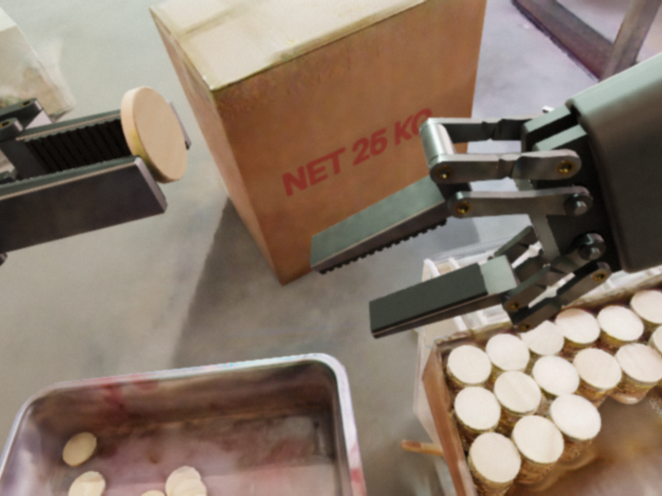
camera depth of the wooden disc located at (x=145, y=109) (millimeters): 162
point (x=261, y=82) range from camera (millimeters): 844
point (x=553, y=49) farther than point (x=425, y=203) by (millimeters): 1636
less depth (point (x=410, y=141) vs point (x=349, y=399)): point (x=349, y=399)
measured depth of point (x=625, y=223) (millimeters): 182
distance from camera to point (x=578, y=239) (millimeters): 199
